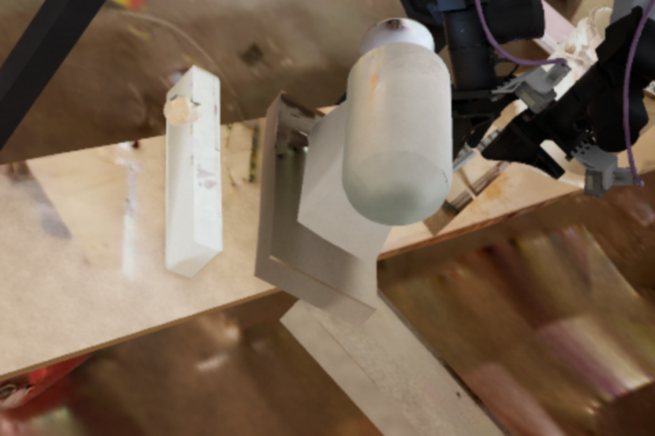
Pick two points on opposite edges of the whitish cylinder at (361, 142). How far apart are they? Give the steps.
Actual size ~ 37.5 cm
Opposite edges: (286, 291), (422, 25)
Size in pixels = sqrt((422 - 286)**2 + (291 - 25)**2) = 299 px
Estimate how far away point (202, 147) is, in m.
1.626
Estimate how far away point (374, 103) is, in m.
1.609
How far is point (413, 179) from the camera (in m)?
1.549
